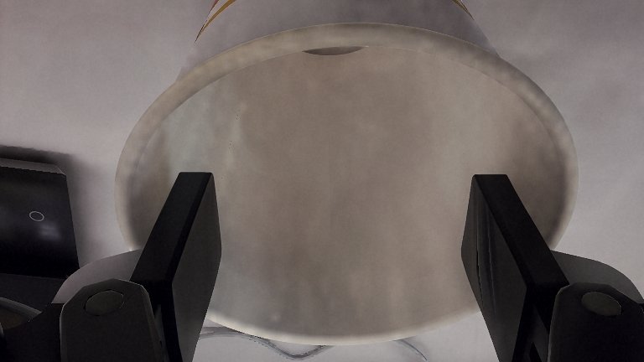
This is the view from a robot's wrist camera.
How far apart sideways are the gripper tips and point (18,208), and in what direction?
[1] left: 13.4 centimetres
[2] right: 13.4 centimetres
[1] left: 13.4 centimetres
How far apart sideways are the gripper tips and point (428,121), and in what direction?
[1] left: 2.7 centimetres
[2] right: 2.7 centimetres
[2] right: 2.7 centimetres
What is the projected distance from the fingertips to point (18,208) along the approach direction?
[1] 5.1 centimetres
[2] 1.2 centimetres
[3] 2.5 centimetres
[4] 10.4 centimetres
[4] 10.4 centimetres
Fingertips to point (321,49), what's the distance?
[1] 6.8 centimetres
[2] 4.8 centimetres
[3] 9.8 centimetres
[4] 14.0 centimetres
[3] 9.8 centimetres
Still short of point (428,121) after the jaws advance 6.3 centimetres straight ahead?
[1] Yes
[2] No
[2] No
